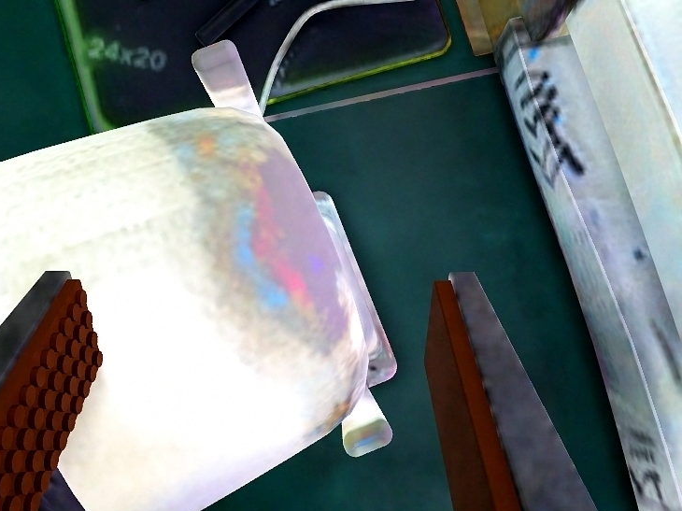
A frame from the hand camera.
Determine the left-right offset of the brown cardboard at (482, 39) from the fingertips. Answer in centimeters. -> right 9.5 cm
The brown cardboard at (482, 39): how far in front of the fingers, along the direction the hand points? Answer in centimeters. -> about 23.7 cm
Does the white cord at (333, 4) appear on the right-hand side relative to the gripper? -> yes
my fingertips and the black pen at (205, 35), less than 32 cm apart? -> yes
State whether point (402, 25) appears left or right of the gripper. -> right
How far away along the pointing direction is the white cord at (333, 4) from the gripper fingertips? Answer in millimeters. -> about 230 mm
